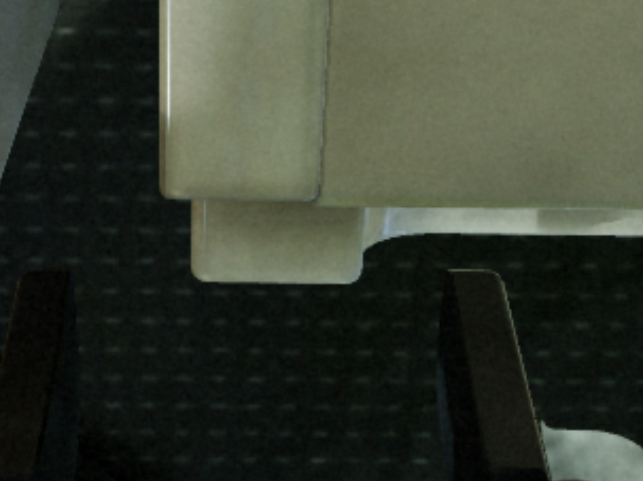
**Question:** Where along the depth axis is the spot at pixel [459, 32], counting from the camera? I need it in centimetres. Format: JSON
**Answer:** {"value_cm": 15.0}

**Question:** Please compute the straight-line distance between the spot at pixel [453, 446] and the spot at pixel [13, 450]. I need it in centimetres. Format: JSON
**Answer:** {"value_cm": 5.4}

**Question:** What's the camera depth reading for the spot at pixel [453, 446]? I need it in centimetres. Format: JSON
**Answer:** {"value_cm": 16.3}

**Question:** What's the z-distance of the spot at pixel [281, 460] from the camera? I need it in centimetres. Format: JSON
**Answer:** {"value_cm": 104.9}

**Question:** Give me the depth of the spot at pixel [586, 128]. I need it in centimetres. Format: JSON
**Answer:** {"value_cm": 15.7}

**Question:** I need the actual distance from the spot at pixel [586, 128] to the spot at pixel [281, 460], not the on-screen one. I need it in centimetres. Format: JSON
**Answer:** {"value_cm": 91.4}

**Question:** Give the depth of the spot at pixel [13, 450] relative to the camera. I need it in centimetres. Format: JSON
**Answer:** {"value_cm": 13.8}

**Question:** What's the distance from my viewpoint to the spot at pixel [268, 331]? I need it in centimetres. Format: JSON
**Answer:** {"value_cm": 99.6}

